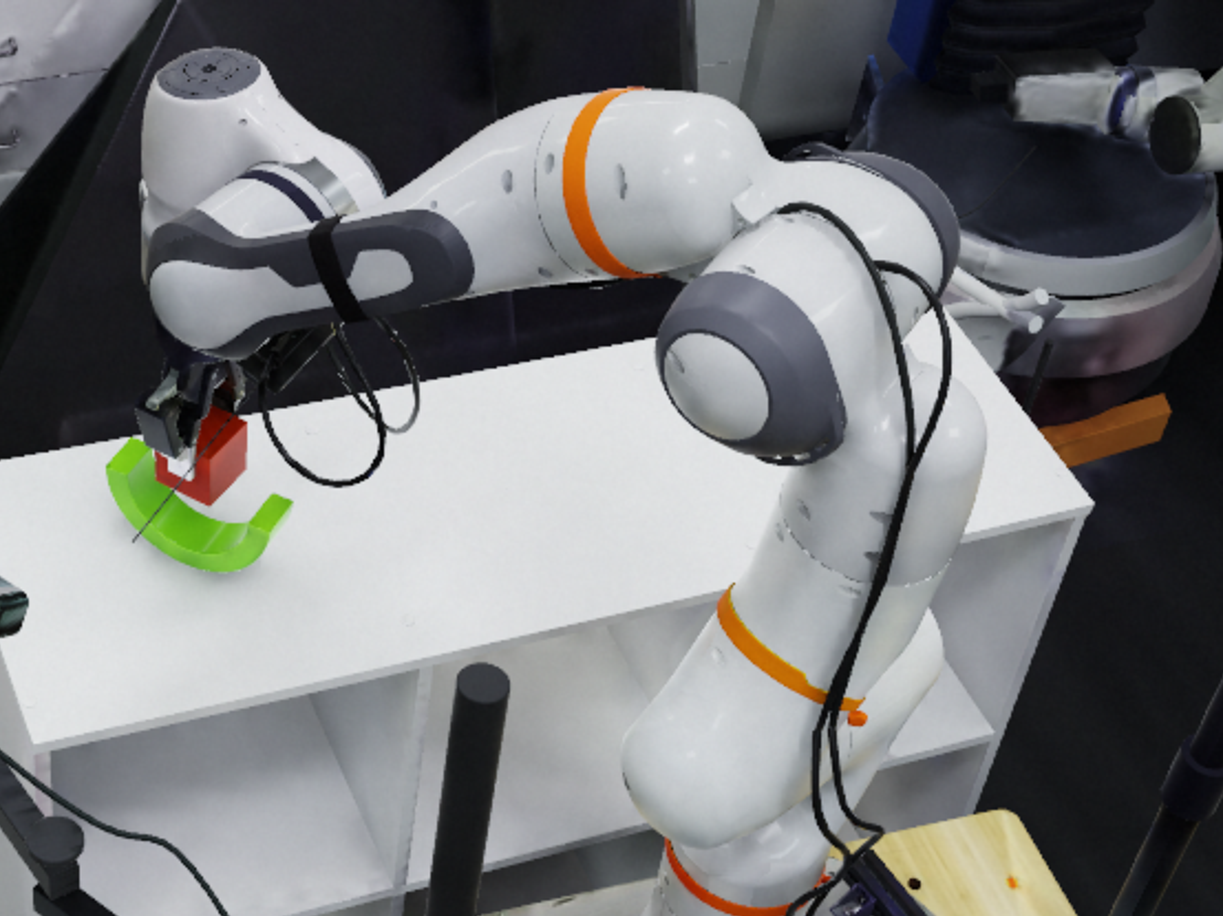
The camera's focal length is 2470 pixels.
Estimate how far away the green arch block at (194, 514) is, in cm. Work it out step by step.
Physical size ≈ 14.1 cm
Opposite edges: (108, 480), (269, 544)
Size in the image = √((269 - 108)² + (544 - 480)²) = 173 px
Distance from the camera = focal length × physical size / size in the image = 2470 × 14.1 / 173 = 201.3 cm
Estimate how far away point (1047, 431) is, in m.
3.44
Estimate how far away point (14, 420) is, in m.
3.13
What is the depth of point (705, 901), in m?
1.70
